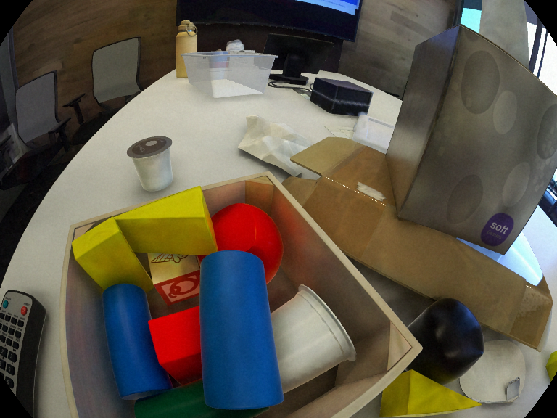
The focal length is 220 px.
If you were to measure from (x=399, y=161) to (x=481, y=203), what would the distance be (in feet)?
0.24

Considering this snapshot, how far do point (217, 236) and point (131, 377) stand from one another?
90 millimetres

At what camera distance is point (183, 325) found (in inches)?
3.44

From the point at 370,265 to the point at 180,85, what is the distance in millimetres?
786

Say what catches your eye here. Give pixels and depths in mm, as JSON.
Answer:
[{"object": "gray box", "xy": [476, 167], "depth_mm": 97}, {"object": "yellow block", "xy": [412, 385], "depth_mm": 73}, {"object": "blue toy", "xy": [249, 358], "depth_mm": 61}, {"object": "black screen", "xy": [297, 47], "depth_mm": 674}]

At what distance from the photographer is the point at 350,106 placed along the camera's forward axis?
475mm

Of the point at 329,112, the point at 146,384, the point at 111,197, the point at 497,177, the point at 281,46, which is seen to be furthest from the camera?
the point at 281,46

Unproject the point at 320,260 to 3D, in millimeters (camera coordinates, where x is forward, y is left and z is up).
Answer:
(109, -21, -26)

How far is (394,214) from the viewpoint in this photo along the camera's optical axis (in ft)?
0.46

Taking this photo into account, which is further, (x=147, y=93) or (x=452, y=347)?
(x=147, y=93)

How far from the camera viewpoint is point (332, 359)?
0.264 ft

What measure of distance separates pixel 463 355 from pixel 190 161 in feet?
1.01

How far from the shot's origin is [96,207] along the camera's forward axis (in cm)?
18.0

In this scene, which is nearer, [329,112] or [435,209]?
[435,209]

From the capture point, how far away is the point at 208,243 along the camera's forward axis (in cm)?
10.7

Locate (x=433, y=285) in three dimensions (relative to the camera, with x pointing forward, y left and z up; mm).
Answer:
(116, -102, -51)

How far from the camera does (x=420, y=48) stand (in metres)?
0.13
